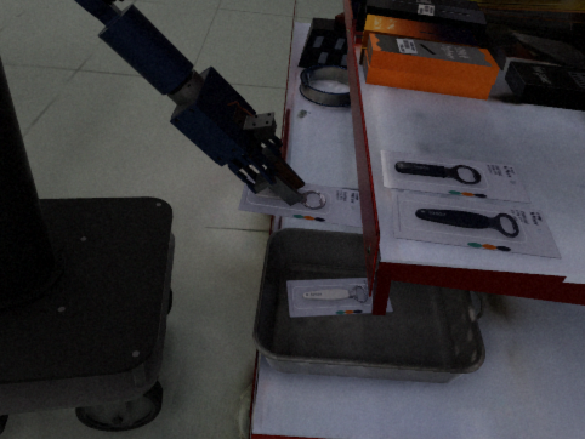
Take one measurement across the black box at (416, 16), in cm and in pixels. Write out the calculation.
Real span: about 19.8 cm
Edge pixels: (365, 8), (486, 28)
Apparent span = sqrt((486 - 365)^2 + (28 - 8)^2) = 123 px
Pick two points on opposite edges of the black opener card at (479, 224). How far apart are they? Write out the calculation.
Real span: about 16.2 cm
Edge pixels: (392, 214), (552, 234)
Apparent span = sqrt((552 - 392)^2 + (234 - 214)^2) = 161 px
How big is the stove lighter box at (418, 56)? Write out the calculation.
Real span: about 18.8 cm
Edge pixels: (366, 49), (499, 68)
Apparent span = sqrt((499 - 366)^2 + (68 - 49)^2) = 134 px
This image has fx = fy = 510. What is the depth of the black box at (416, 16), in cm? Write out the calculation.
Distance from the camera = focal length * real span / apparent span = 510 * 19.8 / 123 = 82.1 cm
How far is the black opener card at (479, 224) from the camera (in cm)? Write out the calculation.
Distance from the camera = focal length * real span / apparent span = 510 * 16.2 / 161 = 51.3 cm
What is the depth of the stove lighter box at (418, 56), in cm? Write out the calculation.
Distance from the camera = focal length * real span / apparent span = 510 * 18.8 / 134 = 71.6 cm
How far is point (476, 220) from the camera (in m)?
0.501
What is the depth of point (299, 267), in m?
0.842
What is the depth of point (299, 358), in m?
0.638
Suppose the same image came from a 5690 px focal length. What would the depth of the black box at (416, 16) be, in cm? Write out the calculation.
Distance from the camera = focal length * real span / apparent span = 5690 * 19.8 / 123 = 916.0 cm
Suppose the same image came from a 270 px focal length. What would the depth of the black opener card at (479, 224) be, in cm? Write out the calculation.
Distance from the camera = focal length * real span / apparent span = 270 * 16.2 / 161 = 27.2 cm
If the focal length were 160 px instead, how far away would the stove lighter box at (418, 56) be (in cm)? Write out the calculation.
Distance from the camera = focal length * real span / apparent span = 160 * 18.8 / 134 = 22.4 cm
